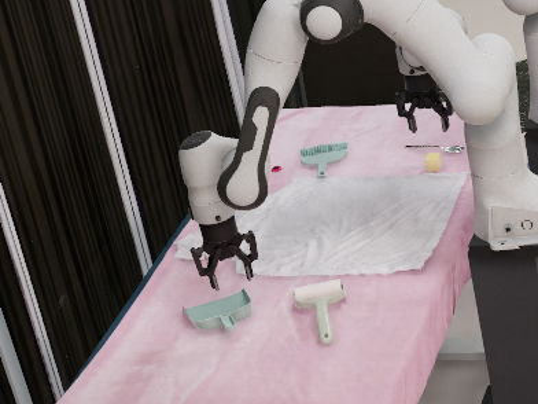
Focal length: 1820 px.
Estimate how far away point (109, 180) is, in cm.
456.8
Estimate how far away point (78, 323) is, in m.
4.453
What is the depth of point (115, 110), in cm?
457.1
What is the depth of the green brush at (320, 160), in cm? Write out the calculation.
Actual size ≈ 10.8 cm
Edge pixels: (302, 164), (345, 157)
Size in pixels = √((345 − 302)² + (164 − 157)²) = 44 px
Distance from the camera = focal length × actual size ÷ size in pixels = 1820 × 10.8 ÷ 44 = 446.7 cm
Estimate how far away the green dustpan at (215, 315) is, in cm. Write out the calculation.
Actual size ≈ 12.8 cm
Edge pixels: (193, 323), (250, 305)
Size in pixels = √((250 − 193)² + (323 − 305)²) = 60 px
Distance from the camera = focal length × actual size ÷ size in pixels = 1820 × 12.8 ÷ 60 = 388.3 cm
